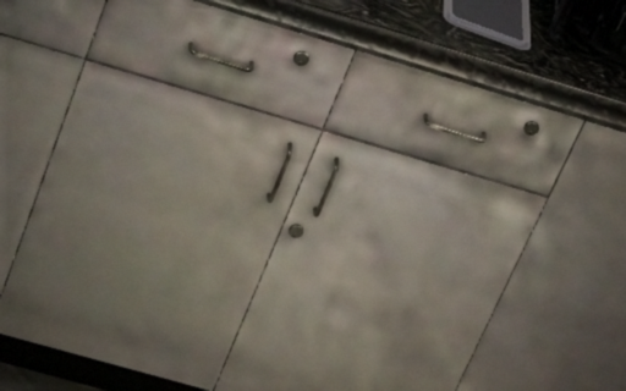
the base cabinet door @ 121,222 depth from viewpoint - 4.15 meters
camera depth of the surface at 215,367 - 4.31 meters
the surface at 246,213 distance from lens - 4.15 meters
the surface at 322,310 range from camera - 4.26 meters
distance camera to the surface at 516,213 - 4.16 meters
